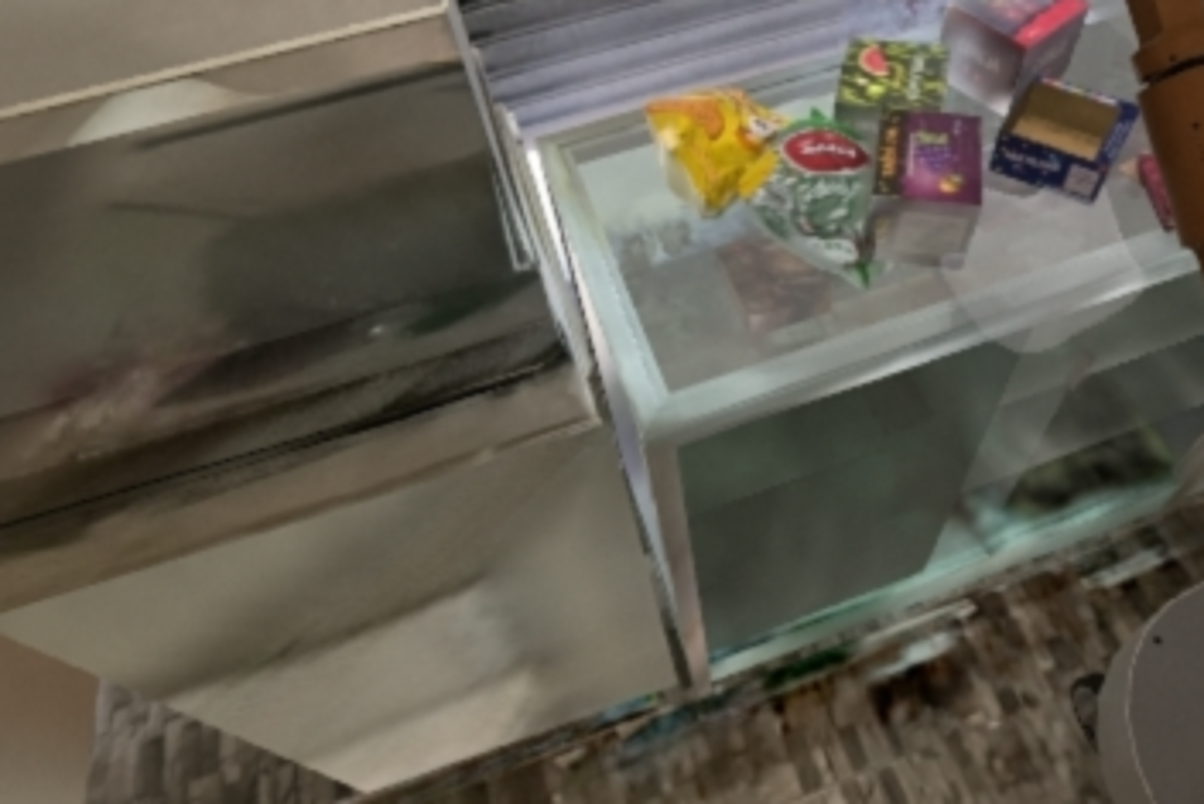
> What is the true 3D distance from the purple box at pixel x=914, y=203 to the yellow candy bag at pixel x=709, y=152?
around 232 mm
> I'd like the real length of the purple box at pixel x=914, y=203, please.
around 167 mm
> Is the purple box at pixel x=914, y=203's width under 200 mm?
yes
